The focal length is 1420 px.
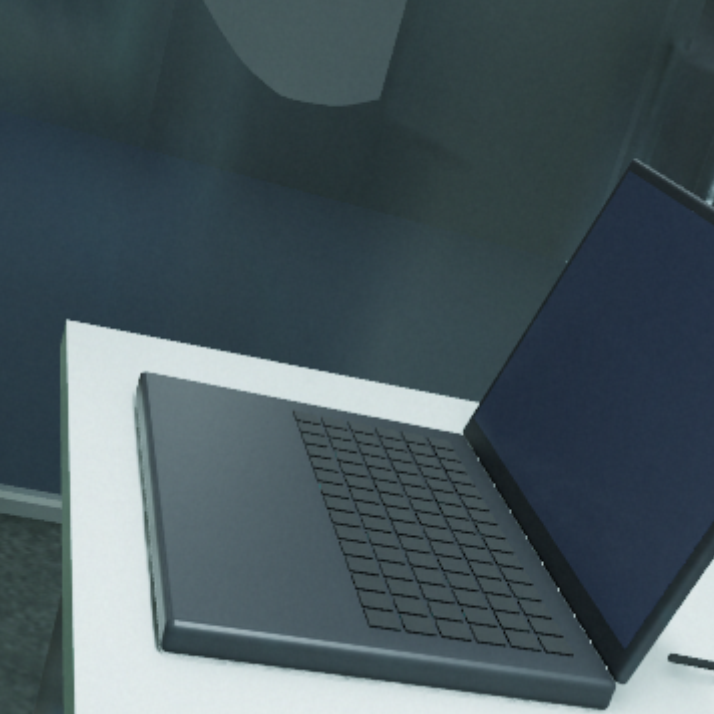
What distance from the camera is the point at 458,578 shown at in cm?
76.6

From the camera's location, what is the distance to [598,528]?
779 mm

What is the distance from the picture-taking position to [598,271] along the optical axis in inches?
36.38

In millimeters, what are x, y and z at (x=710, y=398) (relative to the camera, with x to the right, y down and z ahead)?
(187, 21, 739)

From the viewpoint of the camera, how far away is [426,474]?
2.966ft

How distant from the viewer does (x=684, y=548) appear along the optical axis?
69.7 cm

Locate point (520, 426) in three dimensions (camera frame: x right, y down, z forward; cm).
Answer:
(10.7, 4.5, 92.3)

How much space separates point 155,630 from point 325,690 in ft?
0.28

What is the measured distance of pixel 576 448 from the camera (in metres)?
0.84

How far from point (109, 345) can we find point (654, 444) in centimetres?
43.5

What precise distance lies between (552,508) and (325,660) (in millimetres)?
222

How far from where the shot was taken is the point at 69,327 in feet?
3.44

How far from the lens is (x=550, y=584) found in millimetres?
795

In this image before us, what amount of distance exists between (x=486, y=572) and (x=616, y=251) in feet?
0.82
